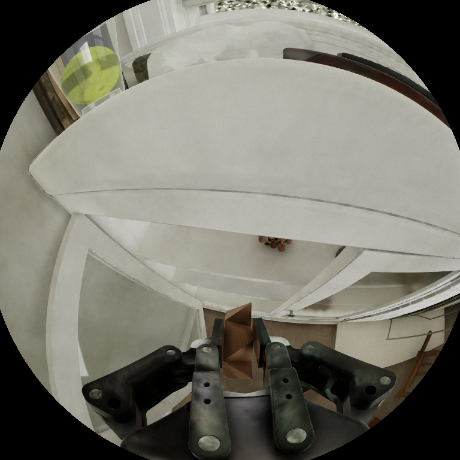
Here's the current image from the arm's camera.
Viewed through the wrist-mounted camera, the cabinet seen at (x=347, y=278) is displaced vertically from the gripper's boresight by 0.008 meters up.
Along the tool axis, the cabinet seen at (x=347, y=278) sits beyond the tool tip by 0.085 meters.
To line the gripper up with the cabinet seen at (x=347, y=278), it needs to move 0.171 meters to the right.
